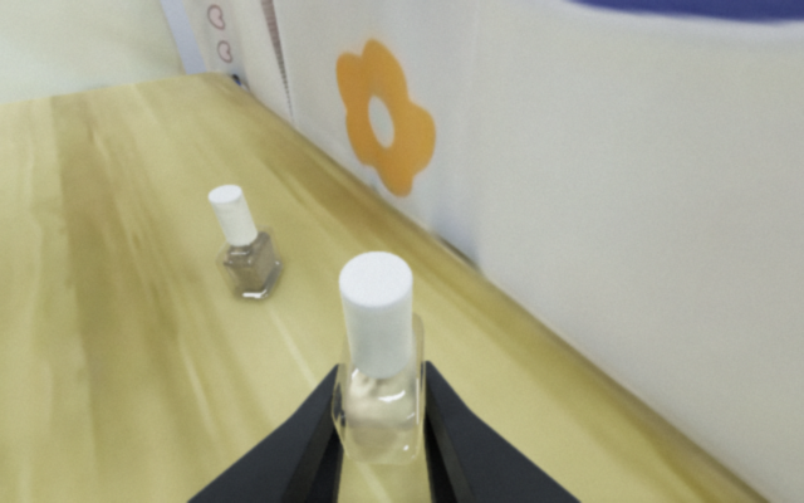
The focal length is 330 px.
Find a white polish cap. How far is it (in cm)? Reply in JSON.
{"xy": [387, 341], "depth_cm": 7.1}
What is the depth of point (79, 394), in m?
0.161
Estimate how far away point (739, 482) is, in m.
0.143
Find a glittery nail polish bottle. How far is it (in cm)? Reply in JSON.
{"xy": [264, 264], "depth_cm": 19.4}
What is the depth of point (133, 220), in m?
0.255
